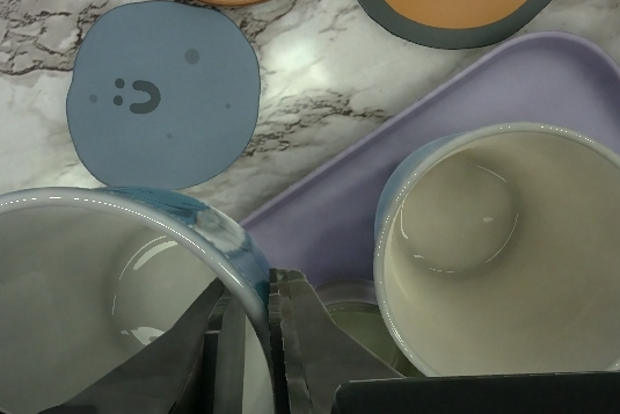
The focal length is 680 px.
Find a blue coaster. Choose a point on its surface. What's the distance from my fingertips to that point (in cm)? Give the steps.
Where the fingertips would meet: pixel (262, 269), depth ≈ 14.3 cm
Blue coaster: pixel (186, 130), depth ≈ 30.1 cm
Forward = object depth - fingertip depth = 30.1 - 14.3 = 15.8 cm
Right of the fingertips ≈ -3.8 cm
Down from the fingertips ≈ -4.7 cm
Straight-line distance = sqrt(forward^2 + right^2 + down^2) = sqrt(15.8^2 + (-3.8)^2 + (-4.7)^2) = 16.9 cm
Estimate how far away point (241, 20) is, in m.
0.295
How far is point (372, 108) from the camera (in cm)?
29.7
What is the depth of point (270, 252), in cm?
30.6
